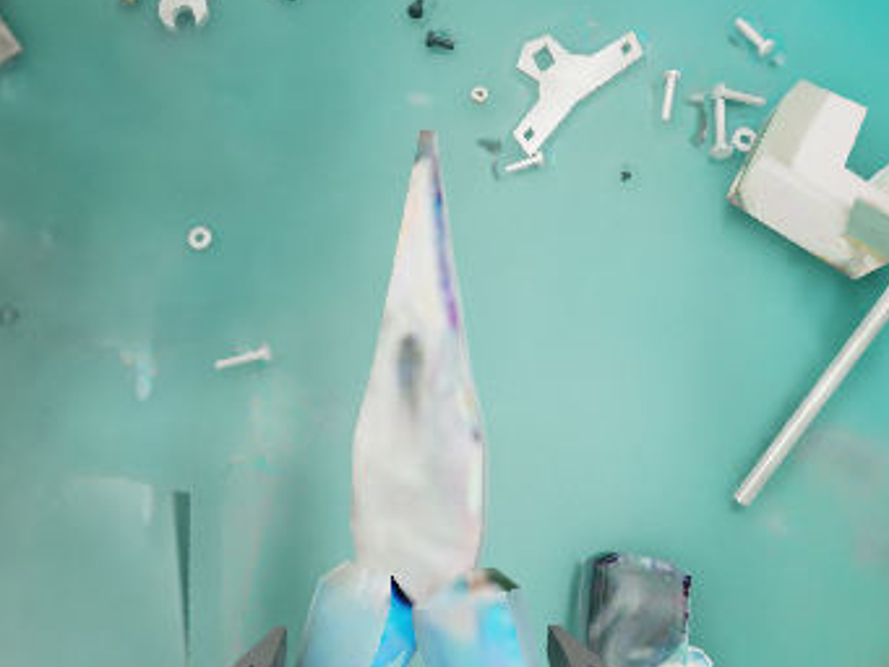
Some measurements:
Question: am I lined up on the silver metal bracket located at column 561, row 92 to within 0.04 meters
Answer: No.

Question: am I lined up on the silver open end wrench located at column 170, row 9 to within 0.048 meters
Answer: No.

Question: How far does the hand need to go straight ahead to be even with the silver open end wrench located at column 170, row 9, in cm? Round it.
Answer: Around 22 centimeters to go.

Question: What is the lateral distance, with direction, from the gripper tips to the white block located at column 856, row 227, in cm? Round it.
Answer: 13 centimeters right, approximately.

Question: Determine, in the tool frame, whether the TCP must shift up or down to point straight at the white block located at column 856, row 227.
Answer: Move up.

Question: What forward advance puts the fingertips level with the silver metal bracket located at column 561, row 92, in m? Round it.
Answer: 0.20 meters more.

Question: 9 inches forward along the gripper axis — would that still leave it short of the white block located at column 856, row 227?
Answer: No.

